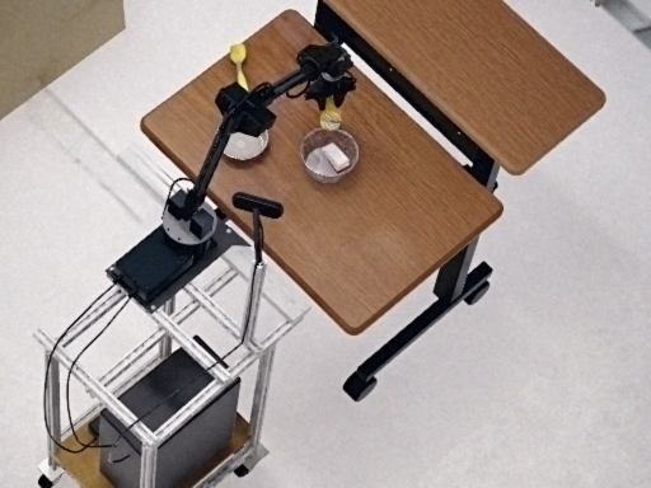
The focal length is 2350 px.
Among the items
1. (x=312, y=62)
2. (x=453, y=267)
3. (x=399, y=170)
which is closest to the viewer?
(x=312, y=62)

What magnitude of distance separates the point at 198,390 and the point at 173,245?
306 mm

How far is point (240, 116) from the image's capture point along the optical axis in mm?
4137

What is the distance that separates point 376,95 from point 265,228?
375mm

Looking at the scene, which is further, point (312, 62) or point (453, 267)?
point (453, 267)

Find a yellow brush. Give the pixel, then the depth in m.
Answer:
(328, 118), 4.479 m

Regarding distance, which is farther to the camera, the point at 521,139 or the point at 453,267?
the point at 453,267

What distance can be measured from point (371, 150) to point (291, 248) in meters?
0.271

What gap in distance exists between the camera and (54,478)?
4.794 m

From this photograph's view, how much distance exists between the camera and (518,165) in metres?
4.436

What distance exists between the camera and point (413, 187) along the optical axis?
454.7 cm

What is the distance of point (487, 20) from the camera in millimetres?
4580

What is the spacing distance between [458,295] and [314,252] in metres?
0.652

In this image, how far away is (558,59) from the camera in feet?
14.944

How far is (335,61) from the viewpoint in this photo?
4.323 metres

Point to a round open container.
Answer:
(343, 141)

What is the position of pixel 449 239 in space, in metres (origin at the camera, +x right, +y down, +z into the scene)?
(0.238, -0.009, 4.501)

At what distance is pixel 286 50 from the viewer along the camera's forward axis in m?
4.664

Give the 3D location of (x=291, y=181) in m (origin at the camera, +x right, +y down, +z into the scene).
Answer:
(-0.065, -0.121, 4.528)
